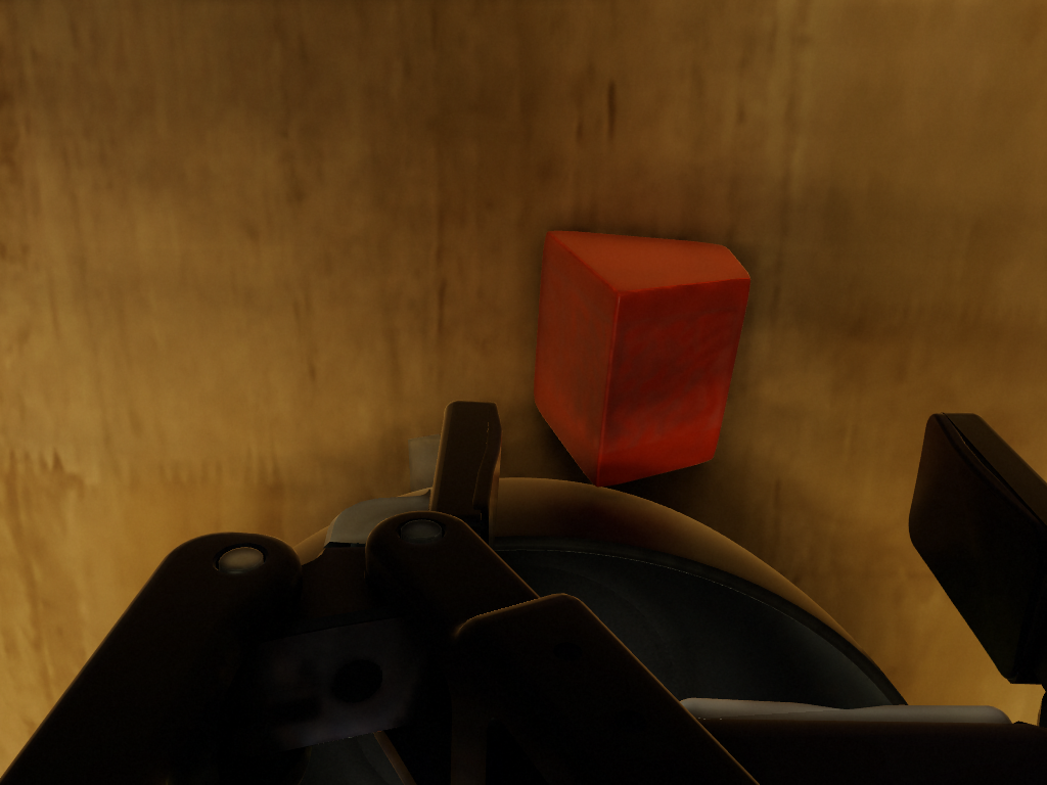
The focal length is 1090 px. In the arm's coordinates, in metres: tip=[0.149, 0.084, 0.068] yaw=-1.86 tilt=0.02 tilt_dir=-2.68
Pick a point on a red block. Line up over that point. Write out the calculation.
Red block: at (678, 342)
Going straight down, the gripper lands at: (666, 359)
Gap right in the image: about 0.002 m
Gap up in the image: about 0.003 m
Image right, in the arm's axes = (cos(yaw), sin(yaw)) = (cos(-1.86), sin(-1.86)) = (-0.285, -0.958)
Image up, in the arm's axes = (-sin(yaw), cos(yaw)) = (0.958, -0.285)
Move = gap right * image right + gap up * image up = 0.002 * (-0.285, -0.958) + 0.003 * (0.958, -0.285) = (0.002, -0.003) m
New position = tip + move = (0.149, 0.084) + (0.002, -0.003) = (0.151, 0.081) m
Length of the move = sqrt(0.002^2 + (-0.003)^2) = 0.004 m
Lined up before moving (within 0.02 m)? 0.004 < 0.02, so yes
